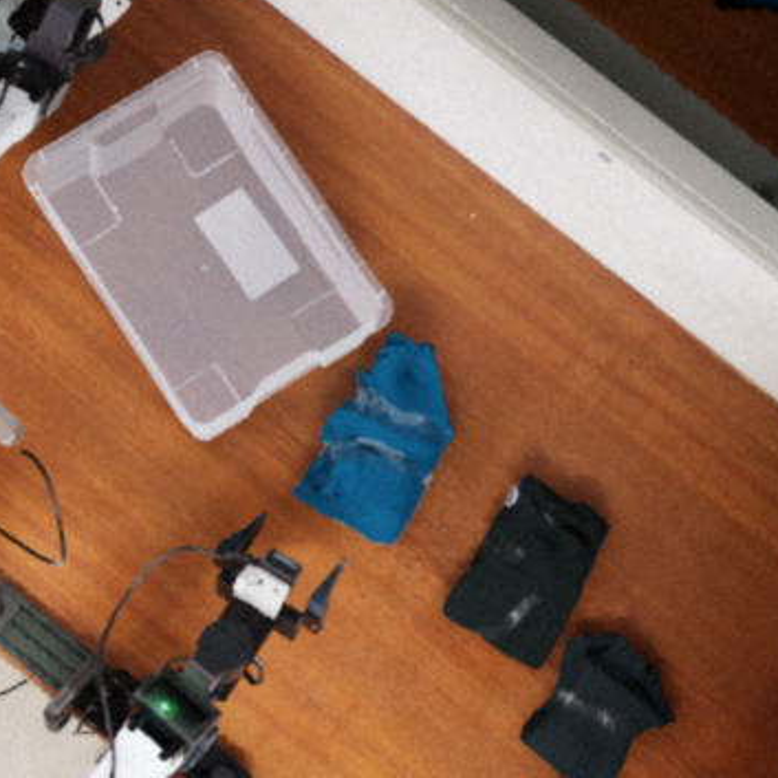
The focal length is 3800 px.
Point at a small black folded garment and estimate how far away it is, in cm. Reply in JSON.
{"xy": [616, 697], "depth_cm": 428.9}
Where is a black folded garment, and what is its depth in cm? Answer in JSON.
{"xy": [527, 622], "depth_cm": 433.5}
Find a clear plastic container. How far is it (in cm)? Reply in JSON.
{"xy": [181, 223], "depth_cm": 446.8}
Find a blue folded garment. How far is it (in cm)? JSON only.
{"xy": [402, 417], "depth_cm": 435.4}
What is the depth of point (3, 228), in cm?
446.7
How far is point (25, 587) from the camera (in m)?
4.332
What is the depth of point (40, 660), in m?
4.286
